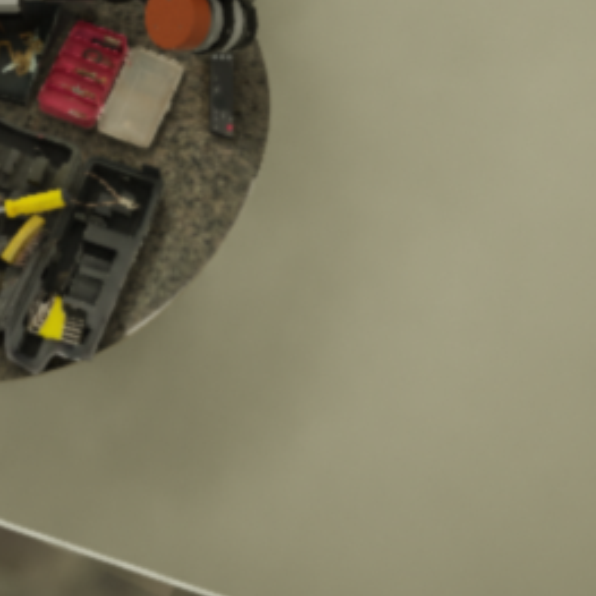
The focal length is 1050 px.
Between the pink organizer box at pixel (128, 114) and point (152, 483), which is at greater depth?
point (152, 483)

distance camera the black tool case at pixel (84, 268)
I need it in m.
approx. 1.66 m

Which is nearest the camera out of point (472, 162) and point (21, 522)?
point (21, 522)

Compute the norm of the vector from the pink organizer box at pixel (128, 114) to point (472, 162). I need it in m.
approx. 1.14 m

how far apart point (569, 390) and point (588, 456)
I need it in m.
approx. 0.15 m

I'm checking: point (588, 456) further than 1.1 m from the camera? Return a boolean.
true

From the camera's point of view, is point (350, 159) more than 5.2 m away? Return a boolean.
false

